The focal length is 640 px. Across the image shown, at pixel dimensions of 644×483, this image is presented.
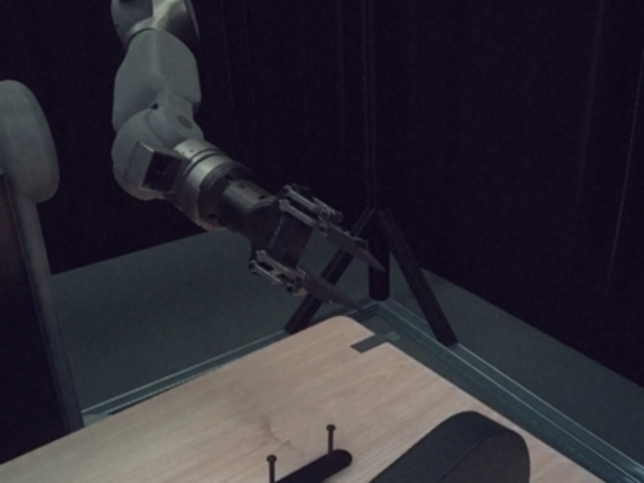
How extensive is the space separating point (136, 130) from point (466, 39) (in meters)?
1.43

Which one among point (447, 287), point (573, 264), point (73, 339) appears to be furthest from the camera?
point (447, 287)

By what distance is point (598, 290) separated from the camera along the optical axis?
1704 millimetres

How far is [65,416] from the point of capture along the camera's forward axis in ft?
3.01

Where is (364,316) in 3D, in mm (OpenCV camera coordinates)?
(132, 232, 1993)

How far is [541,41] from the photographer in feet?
5.41

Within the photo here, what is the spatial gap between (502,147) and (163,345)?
116.2 cm

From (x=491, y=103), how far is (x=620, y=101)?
39.7cm

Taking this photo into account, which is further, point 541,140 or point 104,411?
point 541,140

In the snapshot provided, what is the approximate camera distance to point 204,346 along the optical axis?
1.92m

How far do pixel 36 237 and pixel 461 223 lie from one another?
1532 millimetres

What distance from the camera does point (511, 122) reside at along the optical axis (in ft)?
5.98

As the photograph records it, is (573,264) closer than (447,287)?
Yes

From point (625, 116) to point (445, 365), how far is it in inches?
30.92

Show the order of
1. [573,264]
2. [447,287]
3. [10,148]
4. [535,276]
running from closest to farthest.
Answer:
1. [10,148]
2. [573,264]
3. [535,276]
4. [447,287]

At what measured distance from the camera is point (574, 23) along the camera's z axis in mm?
1579

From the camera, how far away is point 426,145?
2133 millimetres

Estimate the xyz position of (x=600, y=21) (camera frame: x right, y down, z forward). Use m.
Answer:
(0.647, -0.511, 1.498)

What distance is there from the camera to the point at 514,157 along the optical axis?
1850mm

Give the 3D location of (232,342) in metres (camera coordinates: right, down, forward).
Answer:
(-0.267, 0.304, 1.935)

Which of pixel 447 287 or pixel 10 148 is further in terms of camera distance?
pixel 447 287

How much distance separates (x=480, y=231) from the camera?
6.607 ft

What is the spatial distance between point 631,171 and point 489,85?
49.8 cm
